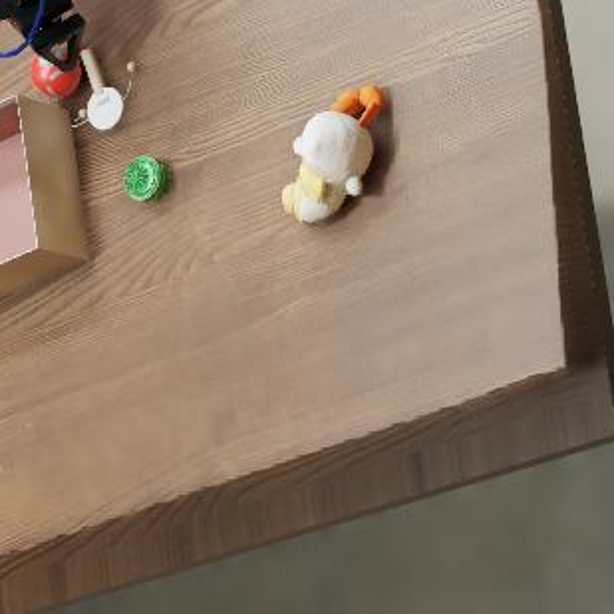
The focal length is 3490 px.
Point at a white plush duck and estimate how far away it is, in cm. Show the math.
Position in the image: (340, 161)
Edges: (315, 222), (347, 91)
Apparent size = √((347 − 315)² + (222 − 91)²) = 135 px
Actual size ≈ 14.8 cm
Distance = focal length × actual size / apparent size = 3490 × 14.8 / 135 = 382.6 cm
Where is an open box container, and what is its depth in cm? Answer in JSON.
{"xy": [6, 195], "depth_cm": 410.0}
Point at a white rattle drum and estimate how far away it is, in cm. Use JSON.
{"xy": [108, 102], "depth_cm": 402.1}
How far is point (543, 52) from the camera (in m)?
3.685
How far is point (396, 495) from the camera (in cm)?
369.6
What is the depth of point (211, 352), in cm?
387.9
